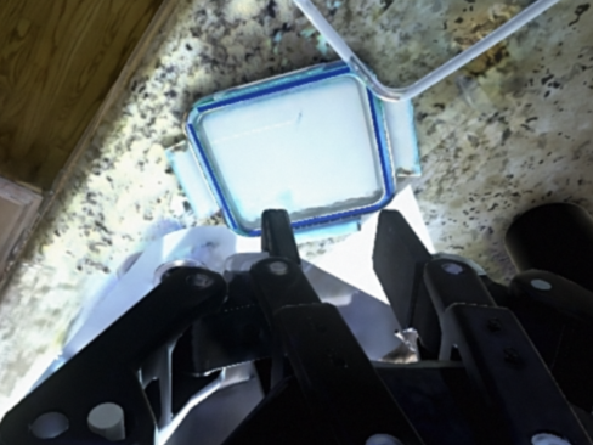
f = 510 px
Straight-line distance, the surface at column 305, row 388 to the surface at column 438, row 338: 56 millimeters.
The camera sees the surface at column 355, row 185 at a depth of 517 millimeters.
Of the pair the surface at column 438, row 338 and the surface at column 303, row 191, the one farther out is the surface at column 303, row 191.
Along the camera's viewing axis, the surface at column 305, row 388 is 87 millimeters out.
